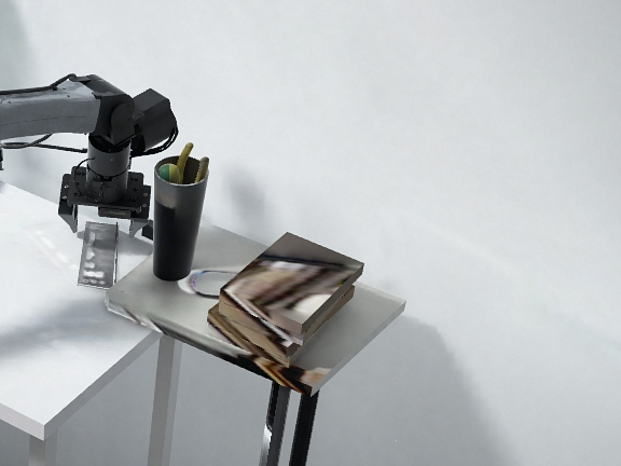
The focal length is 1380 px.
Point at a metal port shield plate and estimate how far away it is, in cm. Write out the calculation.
Pixel: (99, 248)
Edge pixels: (82, 252), (117, 257)
Span in pixels = sqrt((117 - 82)^2 + (257 - 252)^2) = 35 px
Physical span ≈ 5.2 cm
Depth = focal length * physical span / span in pixels = 1380 * 5.2 / 35 = 205.0 cm
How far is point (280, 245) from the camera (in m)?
1.864
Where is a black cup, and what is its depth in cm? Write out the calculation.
Pixel: (171, 222)
Edge pixels: (153, 217), (200, 219)
Span in pixels = sqrt((200 - 153)^2 + (219 - 217)^2) = 47 px
Physical span ≈ 6.3 cm
Depth = focal length * physical span / span in pixels = 1380 * 6.3 / 47 = 185.0 cm
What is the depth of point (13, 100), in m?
1.681
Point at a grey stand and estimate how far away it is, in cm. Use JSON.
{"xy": [147, 298], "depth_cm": 185.8}
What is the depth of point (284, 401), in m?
1.783
